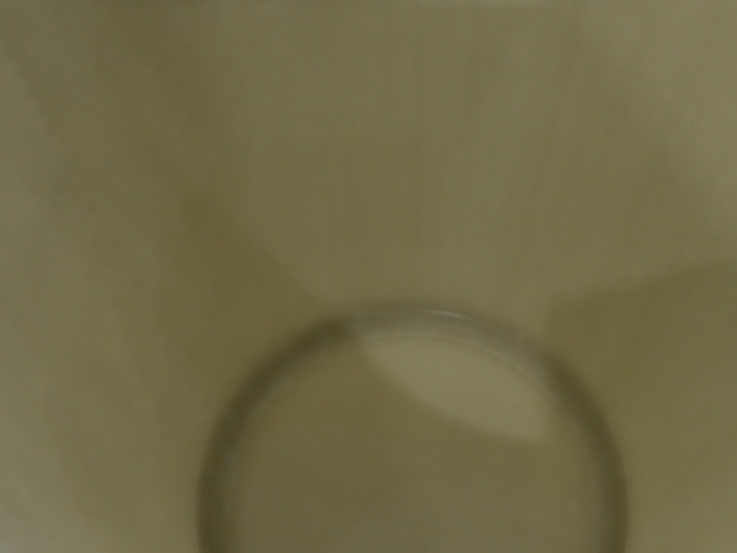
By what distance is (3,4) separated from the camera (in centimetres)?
7.5

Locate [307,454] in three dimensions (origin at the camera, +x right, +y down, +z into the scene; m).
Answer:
(-0.010, 0.028, 0.138)

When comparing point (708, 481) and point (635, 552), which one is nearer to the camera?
point (708, 481)

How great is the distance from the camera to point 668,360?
0.110 m

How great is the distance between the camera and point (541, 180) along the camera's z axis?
4.56 inches

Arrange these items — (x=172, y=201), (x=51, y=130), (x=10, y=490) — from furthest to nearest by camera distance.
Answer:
(x=172, y=201), (x=51, y=130), (x=10, y=490)

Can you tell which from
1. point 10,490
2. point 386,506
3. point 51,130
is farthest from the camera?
point 386,506

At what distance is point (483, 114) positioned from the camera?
4.38 inches

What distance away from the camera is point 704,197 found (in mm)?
94

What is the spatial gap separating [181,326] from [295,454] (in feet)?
0.105

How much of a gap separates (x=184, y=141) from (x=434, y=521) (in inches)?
2.69

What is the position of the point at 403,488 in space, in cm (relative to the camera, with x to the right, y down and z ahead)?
(0.5, 3.3, 13.4)

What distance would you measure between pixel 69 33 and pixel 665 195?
0.067 metres

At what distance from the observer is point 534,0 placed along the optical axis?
95mm

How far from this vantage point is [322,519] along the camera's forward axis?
132 mm

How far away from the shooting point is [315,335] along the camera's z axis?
148 mm

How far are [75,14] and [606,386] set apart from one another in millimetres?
91

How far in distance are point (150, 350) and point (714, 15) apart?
0.077m

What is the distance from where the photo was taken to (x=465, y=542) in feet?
0.425

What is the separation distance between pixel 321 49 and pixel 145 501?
59 mm

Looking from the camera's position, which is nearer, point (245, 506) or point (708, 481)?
point (708, 481)

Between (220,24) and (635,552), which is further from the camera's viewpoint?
(635,552)

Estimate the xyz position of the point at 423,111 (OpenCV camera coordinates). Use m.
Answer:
(0.007, -0.022, 0.113)
